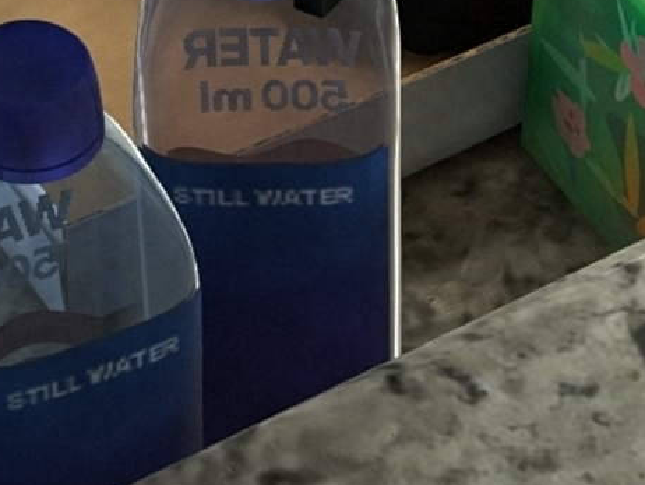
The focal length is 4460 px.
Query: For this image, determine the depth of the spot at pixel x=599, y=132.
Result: approx. 110.9 cm
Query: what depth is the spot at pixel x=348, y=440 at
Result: approx. 93.9 cm
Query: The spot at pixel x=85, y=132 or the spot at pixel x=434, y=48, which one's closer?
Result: the spot at pixel x=85, y=132
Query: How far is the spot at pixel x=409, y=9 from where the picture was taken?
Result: approx. 116.9 cm
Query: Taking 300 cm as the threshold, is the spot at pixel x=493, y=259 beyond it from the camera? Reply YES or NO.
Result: NO
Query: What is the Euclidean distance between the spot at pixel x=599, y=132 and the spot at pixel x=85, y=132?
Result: approx. 21.6 cm
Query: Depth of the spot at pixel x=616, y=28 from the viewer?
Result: approx. 107.7 cm
